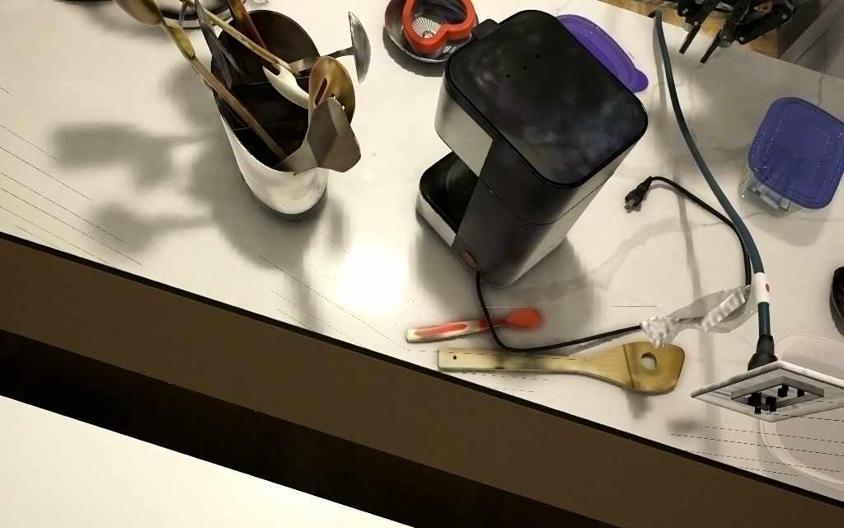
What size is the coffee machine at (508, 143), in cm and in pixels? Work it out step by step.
Actual size ≈ 27.2 cm
Endpoints: (436, 232), (587, 48)
Size in the image = √((587 − 436)² + (232 − 48)²) = 238 px
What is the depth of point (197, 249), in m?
0.735
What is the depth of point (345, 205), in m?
0.781
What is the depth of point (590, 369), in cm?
73.0
